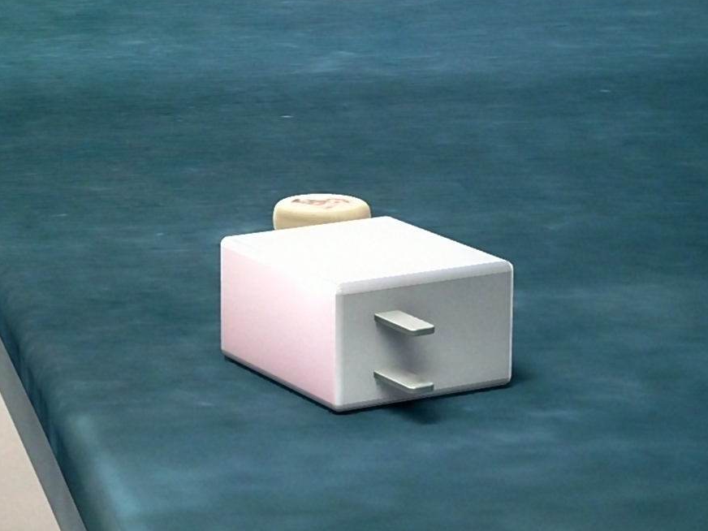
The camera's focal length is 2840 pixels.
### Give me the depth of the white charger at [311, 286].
The depth at the white charger at [311, 286] is 613 mm.

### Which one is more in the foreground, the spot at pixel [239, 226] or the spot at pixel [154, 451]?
In this photo, of the spot at pixel [239, 226] and the spot at pixel [154, 451], the one closer to the camera is the spot at pixel [154, 451].

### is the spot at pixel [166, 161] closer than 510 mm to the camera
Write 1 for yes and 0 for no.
0

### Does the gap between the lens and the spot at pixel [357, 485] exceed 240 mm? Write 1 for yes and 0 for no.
1

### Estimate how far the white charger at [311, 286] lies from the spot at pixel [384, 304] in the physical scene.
Between the spot at pixel [384, 304] and the white charger at [311, 286], the distance is 16 mm.

